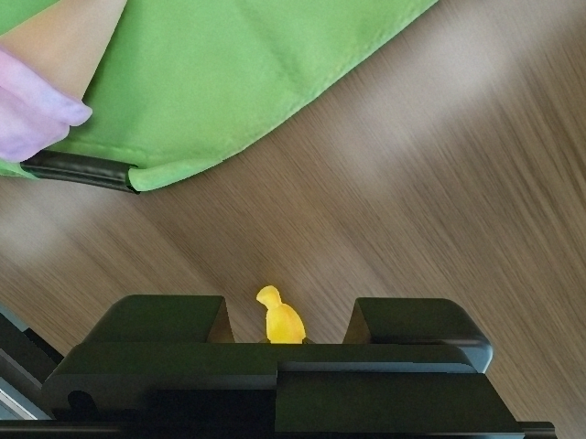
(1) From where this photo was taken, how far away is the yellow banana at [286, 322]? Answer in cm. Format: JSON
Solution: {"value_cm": 13.7}
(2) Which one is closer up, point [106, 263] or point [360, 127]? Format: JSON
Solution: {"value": "point [360, 127]"}
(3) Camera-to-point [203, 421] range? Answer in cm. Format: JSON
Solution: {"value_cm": 3.8}
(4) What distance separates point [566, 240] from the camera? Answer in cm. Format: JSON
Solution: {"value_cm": 14.7}
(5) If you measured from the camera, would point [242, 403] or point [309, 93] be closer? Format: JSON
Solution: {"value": "point [242, 403]"}
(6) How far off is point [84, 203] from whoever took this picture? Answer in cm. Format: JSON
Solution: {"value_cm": 14.5}
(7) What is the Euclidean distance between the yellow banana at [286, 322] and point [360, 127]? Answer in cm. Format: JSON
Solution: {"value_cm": 10.1}
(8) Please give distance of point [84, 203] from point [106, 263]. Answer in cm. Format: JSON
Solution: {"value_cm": 3.5}
